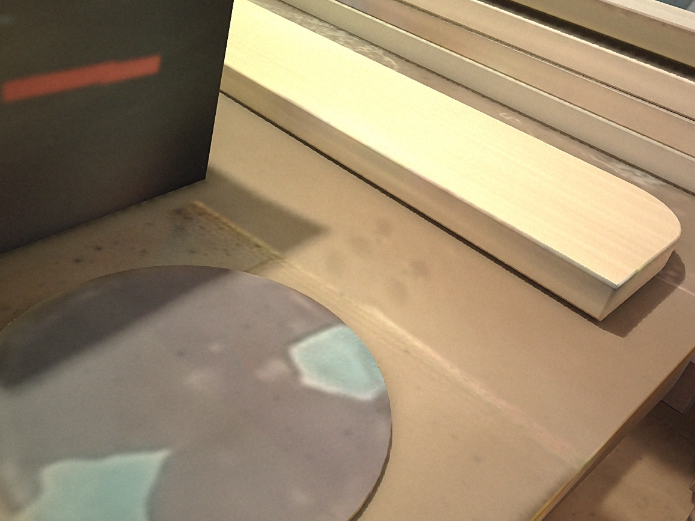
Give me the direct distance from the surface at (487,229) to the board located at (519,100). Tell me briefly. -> About 193 mm, straight-line.
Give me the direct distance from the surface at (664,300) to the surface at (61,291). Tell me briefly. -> About 241 mm, straight-line.
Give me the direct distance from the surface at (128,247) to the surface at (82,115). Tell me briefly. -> About 51 mm, straight-line.
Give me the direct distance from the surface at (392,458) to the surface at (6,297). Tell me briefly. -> About 134 mm, straight-line.
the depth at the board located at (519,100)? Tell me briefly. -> 438 mm.
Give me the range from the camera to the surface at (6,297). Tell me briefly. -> Maybe 213 mm.
